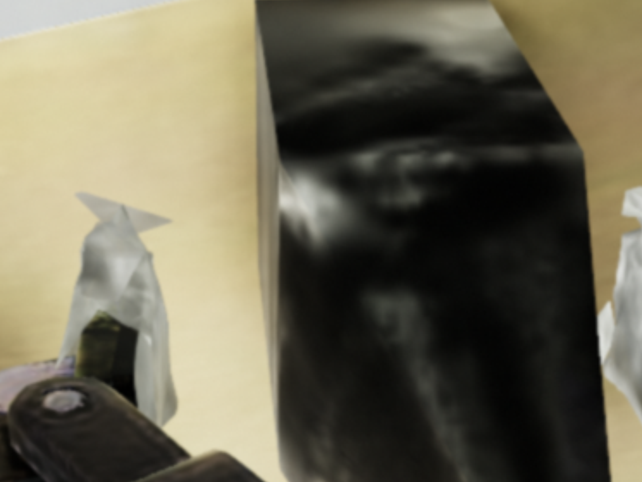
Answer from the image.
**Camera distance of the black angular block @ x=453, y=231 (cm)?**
16.1

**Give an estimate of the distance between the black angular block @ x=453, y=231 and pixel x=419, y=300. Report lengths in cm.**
1.1

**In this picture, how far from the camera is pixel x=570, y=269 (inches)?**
6.4

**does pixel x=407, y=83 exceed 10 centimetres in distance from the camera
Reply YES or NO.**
YES

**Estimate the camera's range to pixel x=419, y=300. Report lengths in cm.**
15.8

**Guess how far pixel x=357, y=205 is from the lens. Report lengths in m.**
0.161

